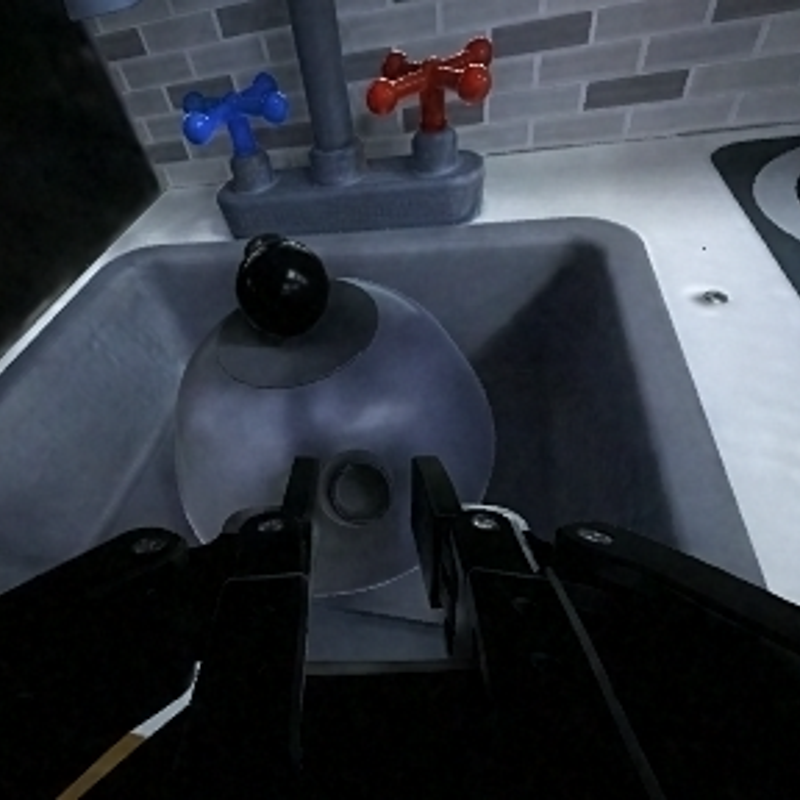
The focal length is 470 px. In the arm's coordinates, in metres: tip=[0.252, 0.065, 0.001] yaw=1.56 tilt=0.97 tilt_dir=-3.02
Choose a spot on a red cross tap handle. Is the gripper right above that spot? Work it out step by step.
Red cross tap handle: pixel (398, 87)
Where the gripper would land: (372, 520)
Offset right in the picture ~ 0.027 m
Offset up in the picture ~ 0.140 m
Picture right, in the arm's axes = (cos(yaw), sin(yaw)) = (cos(1.56), sin(1.56)) = (0.011, 1.000)
Picture up, in the arm's axes = (-sin(yaw), cos(yaw)) = (-1.000, 0.011)
Move = offset right * picture right + offset up * picture up = 0.027 * (0.011, 1.000) + 0.140 * (-1.000, 0.011) = (-0.140, 0.029) m
New position = tip + move = (0.252, 0.065) + (-0.140, 0.029) = (0.112, 0.094) m
Length of the move = sqrt((-0.140)**2 + 0.029**2) = 0.143 m
Lined up (within 0.02 m)? 0.143 >= 0.02, so no
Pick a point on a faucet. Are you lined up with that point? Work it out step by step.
Faucet: pixel (323, 65)
Where the gripper would land: (372, 520)
Offset right in the picture ~ -0.001 m
Offset up in the picture ~ 0.154 m
Picture right, in the arm's axes = (cos(yaw), sin(yaw)) = (cos(1.56), sin(1.56)) = (0.011, 1.000)
Picture up, in the arm's axes = (-sin(yaw), cos(yaw)) = (-1.000, 0.011)
Move = offset right * picture right + offset up * picture up = -0.001 * (0.011, 1.000) + 0.154 * (-1.000, 0.011) = (-0.154, 0.001) m
New position = tip + move = (0.252, 0.065) + (-0.154, 0.001) = (0.098, 0.066) m
Length of the move = sqrt((-0.154)**2 + 0.001**2) = 0.154 m
Lined up (within 0.02 m)? 0.154 >= 0.02, so no
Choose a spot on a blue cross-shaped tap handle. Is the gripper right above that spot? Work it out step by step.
Blue cross-shaped tap handle: pixel (223, 106)
Where the gripper would land: (372, 520)
Offset right in the picture ~ -0.048 m
Offset up in the picture ~ 0.164 m
Picture right, in the arm's axes = (cos(yaw), sin(yaw)) = (cos(1.56), sin(1.56)) = (0.011, 1.000)
Picture up, in the arm's axes = (-sin(yaw), cos(yaw)) = (-1.000, 0.011)
Move = offset right * picture right + offset up * picture up = -0.048 * (0.011, 1.000) + 0.164 * (-1.000, 0.011) = (-0.165, -0.046) m
New position = tip + move = (0.252, 0.065) + (-0.165, -0.046) = (0.087, 0.019) m
Length of the move = sqrt((-0.165)**2 + (-0.046)**2) = 0.171 m
Lined up (within 0.02 m)? 0.171 >= 0.02, so no
